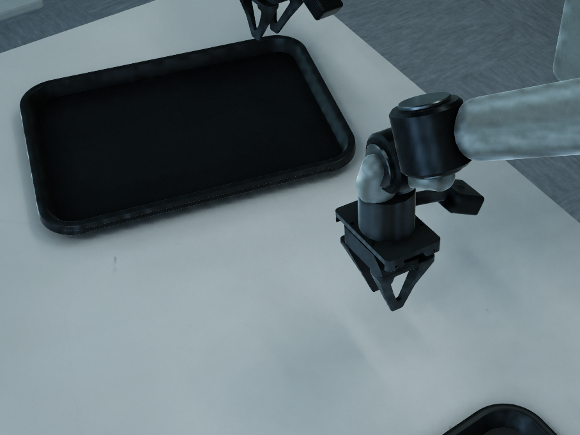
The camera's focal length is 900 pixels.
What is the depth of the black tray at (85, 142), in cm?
121.6
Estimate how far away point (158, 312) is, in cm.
104.3
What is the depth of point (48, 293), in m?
1.058
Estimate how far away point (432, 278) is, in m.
1.086
